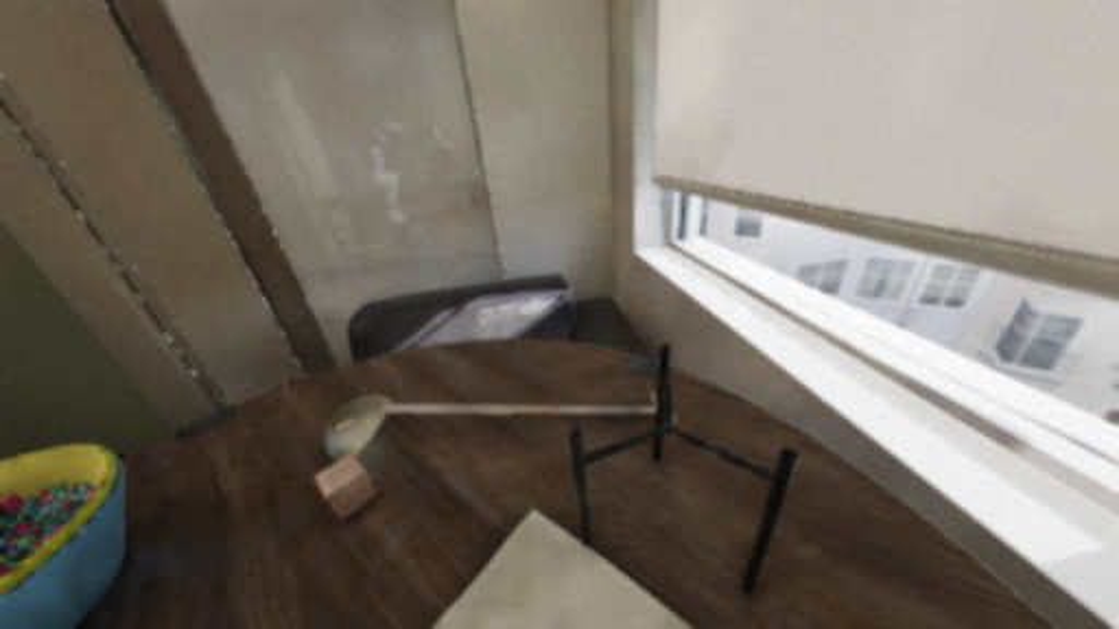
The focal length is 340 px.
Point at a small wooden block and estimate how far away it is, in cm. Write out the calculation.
Location: (337, 488)
Opposite edges: (331, 465), (358, 506)
Size in pixels = √((358 − 331)² + (506 − 465)²) = 49 px
True size ≈ 3.9 cm
Depth = focal length × true size ÷ size in pixels = 340 × 3.9 ÷ 49 = 27.1 cm
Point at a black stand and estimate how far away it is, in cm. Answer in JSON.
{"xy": [776, 485], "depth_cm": 16.0}
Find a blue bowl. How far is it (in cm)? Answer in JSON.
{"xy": [73, 590], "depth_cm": 20.5}
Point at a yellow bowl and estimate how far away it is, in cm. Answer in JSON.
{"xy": [86, 464], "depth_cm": 25.7}
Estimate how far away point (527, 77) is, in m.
1.371
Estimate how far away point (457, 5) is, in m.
1.244
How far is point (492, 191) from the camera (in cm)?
153.7
